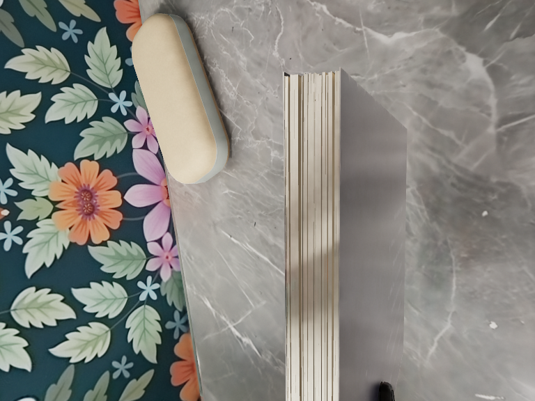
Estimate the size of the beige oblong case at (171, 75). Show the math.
Actual span: about 17.7 cm
Edges: (151, 15), (207, 180)
Apparent span = sqrt((207 - 151)^2 + (180 - 15)^2) = 174 px
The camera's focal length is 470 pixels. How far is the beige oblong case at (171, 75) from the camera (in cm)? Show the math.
Distance from the camera = focal length * actual span / apparent span = 470 * 17.7 / 174 = 47.8 cm
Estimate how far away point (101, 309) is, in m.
0.59
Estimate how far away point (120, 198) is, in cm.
61.2
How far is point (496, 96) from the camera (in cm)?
28.8
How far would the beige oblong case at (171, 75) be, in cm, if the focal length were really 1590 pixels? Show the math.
Distance from the camera = focal length * actual span / apparent span = 1590 * 17.7 / 174 = 161.7 cm
